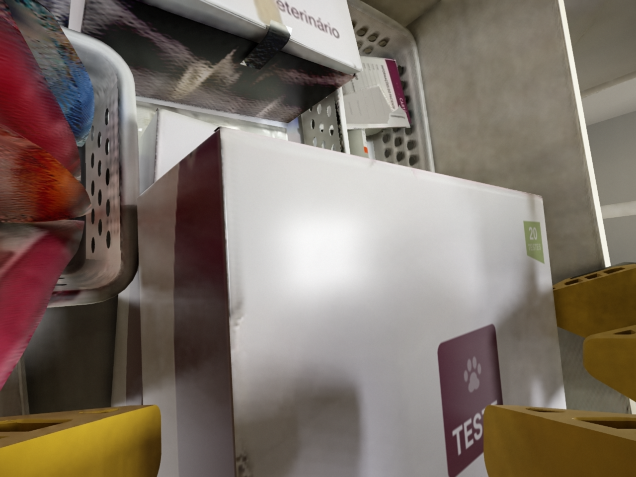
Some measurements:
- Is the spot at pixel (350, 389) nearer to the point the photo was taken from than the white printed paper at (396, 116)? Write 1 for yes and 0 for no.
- 1
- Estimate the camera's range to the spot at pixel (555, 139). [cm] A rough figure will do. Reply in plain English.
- From the viewpoint of this photo, the spot at pixel (555, 139) is 26 cm away.
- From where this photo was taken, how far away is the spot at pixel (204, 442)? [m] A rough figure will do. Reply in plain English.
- The distance between the lens and the spot at pixel (204, 442) is 0.09 m.
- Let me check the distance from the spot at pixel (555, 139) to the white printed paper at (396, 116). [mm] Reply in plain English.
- The estimated distance from the white printed paper at (396, 116) to the spot at pixel (555, 139) is 138 mm.
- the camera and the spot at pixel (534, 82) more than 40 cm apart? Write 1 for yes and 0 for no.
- 0
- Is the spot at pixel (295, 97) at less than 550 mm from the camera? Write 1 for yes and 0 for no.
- 1
